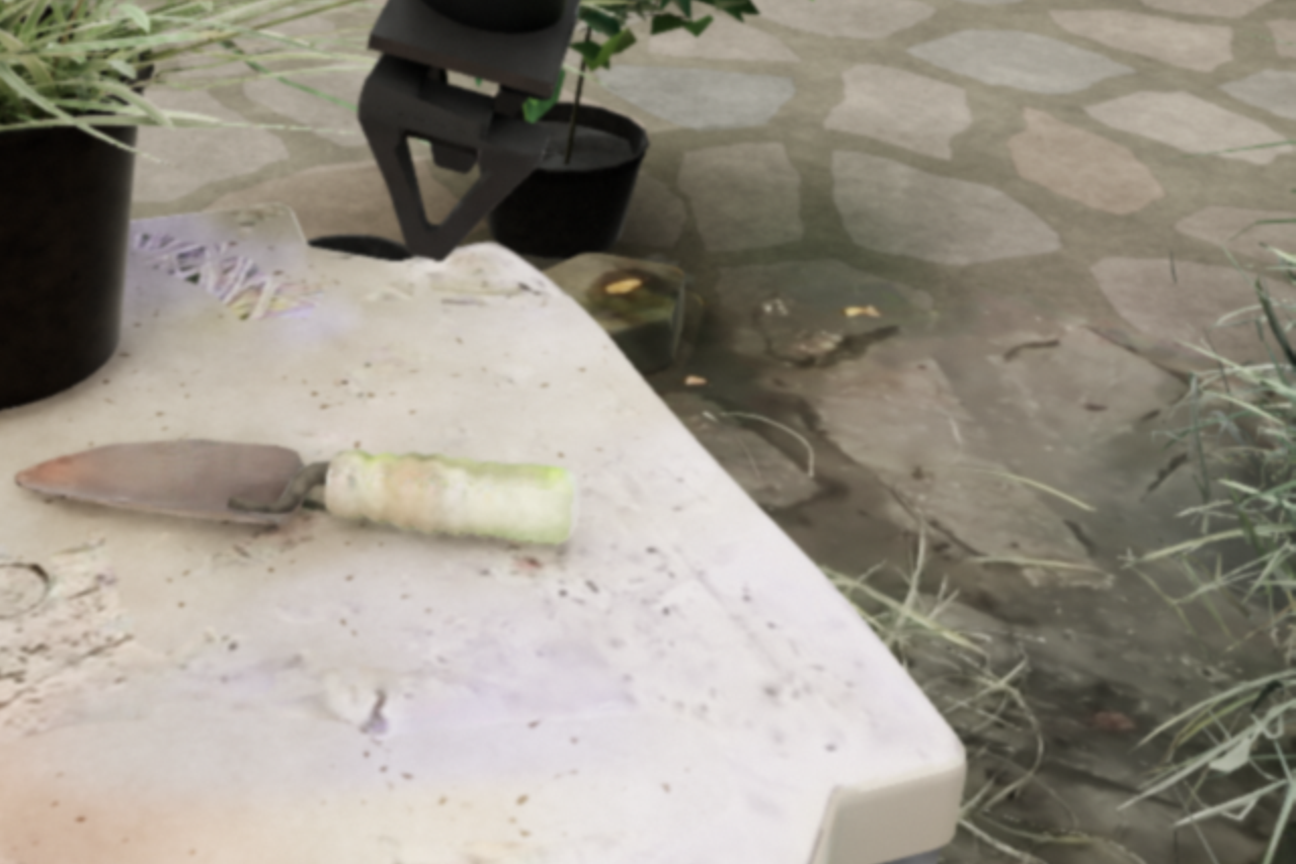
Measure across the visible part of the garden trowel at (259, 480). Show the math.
Real size ≈ 26.2 cm
Opposite edges: (36, 464), (579, 505)
Size in pixels = √((579 - 36)² + (505 - 464)²) = 545 px
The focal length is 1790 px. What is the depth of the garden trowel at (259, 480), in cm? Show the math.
Distance from the camera = focal length × real size / size in pixels = 1790 × 26.2 / 545 = 86.1 cm
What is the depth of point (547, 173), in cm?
247.0
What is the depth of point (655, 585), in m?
0.787
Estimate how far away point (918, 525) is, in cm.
200.7
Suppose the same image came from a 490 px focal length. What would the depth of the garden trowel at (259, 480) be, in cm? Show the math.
Distance from the camera = focal length × real size / size in pixels = 490 × 26.2 / 545 = 23.6 cm
